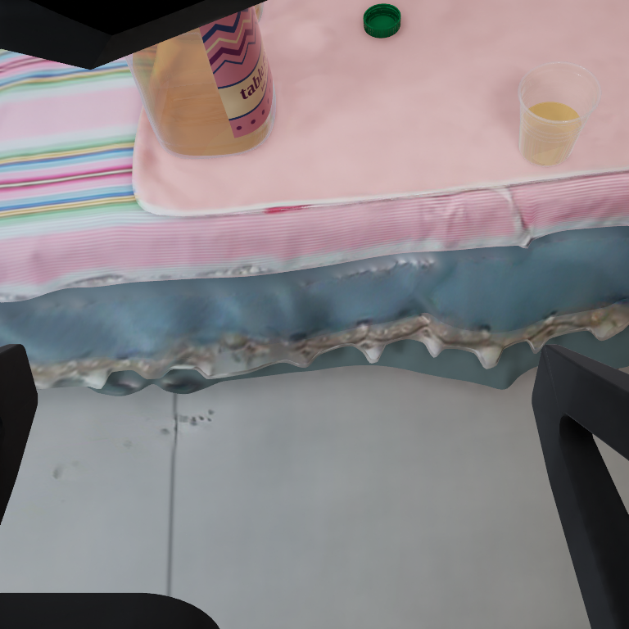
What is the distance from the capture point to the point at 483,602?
856mm

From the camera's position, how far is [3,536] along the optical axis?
38.32 inches

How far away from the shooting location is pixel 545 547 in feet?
2.88

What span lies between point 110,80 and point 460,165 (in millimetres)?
381

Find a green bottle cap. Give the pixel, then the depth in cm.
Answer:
(381, 24), 71.1 cm

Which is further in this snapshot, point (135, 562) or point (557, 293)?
point (135, 562)

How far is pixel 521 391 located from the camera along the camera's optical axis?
3.197 ft

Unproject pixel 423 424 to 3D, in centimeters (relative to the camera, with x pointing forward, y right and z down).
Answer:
(97.0, 15.9, 16.0)

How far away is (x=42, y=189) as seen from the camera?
2.181ft

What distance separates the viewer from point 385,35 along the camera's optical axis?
0.70 metres

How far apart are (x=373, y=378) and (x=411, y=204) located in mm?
439

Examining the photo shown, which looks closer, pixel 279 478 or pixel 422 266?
pixel 422 266

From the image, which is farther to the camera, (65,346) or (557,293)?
(65,346)

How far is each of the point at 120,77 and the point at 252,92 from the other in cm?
19.3

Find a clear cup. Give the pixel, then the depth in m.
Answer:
[555, 134], 0.563 m

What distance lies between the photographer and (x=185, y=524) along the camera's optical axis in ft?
3.11

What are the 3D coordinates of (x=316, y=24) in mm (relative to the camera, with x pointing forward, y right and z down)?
(724, 2, -316)

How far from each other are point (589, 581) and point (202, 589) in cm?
88.5

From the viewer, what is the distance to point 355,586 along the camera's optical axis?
884 millimetres
